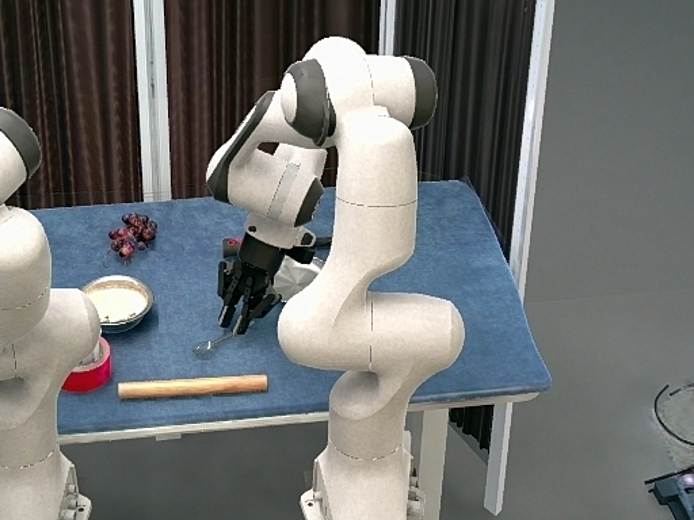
Please report the distance between the lens and the stick at x=136, y=389. Answer in m. Just the number.
2.68
In this picture, how far from the camera is the metal bowl at x=118, y=283 (m)? Just the number.
2.88
From the camera, how far is the point at x=256, y=355 (m)? Just the number.
2.79
how far away is the point at x=186, y=408 from the camera in this shot
Answer in m. Just the number.
2.68
